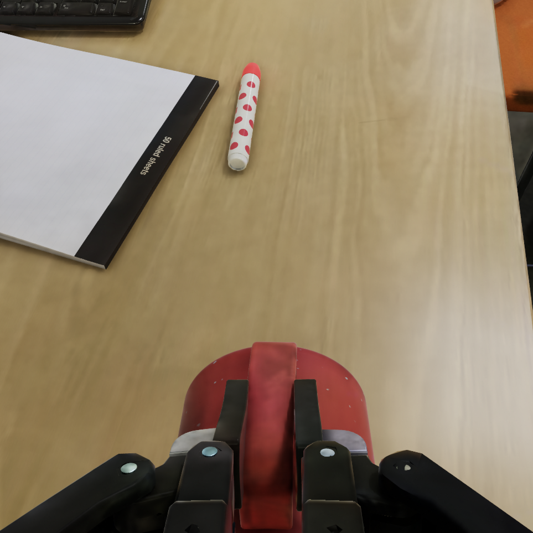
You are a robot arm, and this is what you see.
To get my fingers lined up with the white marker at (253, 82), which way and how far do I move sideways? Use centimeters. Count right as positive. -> -2.3
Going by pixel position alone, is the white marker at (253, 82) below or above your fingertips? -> above
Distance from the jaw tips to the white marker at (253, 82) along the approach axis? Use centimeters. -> 34.2
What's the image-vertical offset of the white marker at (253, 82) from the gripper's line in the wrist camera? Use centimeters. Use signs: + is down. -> -12.1
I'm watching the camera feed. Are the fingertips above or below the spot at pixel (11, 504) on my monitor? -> above
